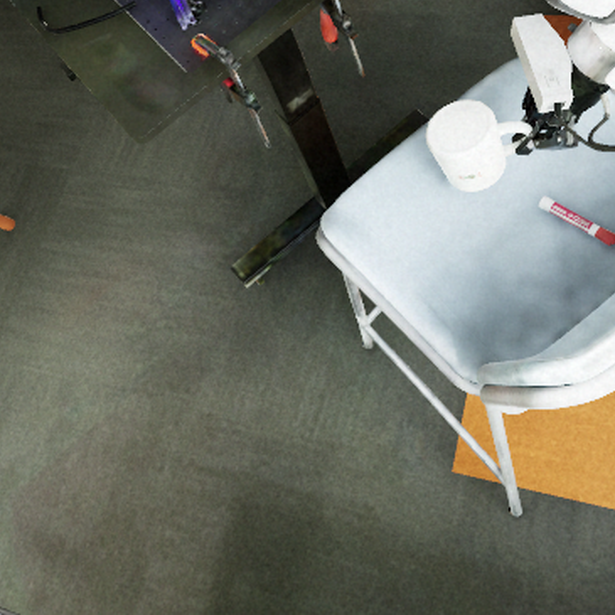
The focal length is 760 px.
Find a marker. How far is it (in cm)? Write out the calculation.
Position in the image: (553, 209)
Edges: (541, 200), (596, 230)
Size in pixels = sqrt((596 - 541)^2 + (230 - 200)^2) = 63 px
Physical size: about 9.0 cm
Depth = focal length * physical size / size in pixels = 760 * 9.0 / 63 = 108.6 cm
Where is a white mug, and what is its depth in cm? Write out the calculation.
Position in the image: (455, 133)
Edges: (433, 116), (505, 164)
Size in pixels = sqrt((505 - 433)^2 + (164 - 116)^2) = 87 px
Physical size: about 12.8 cm
Depth = focal length * physical size / size in pixels = 760 * 12.8 / 87 = 111.8 cm
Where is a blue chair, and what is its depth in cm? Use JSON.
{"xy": [472, 292], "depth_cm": 109.4}
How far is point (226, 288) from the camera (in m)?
1.914
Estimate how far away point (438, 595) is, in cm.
149.8
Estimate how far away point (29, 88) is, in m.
2.407
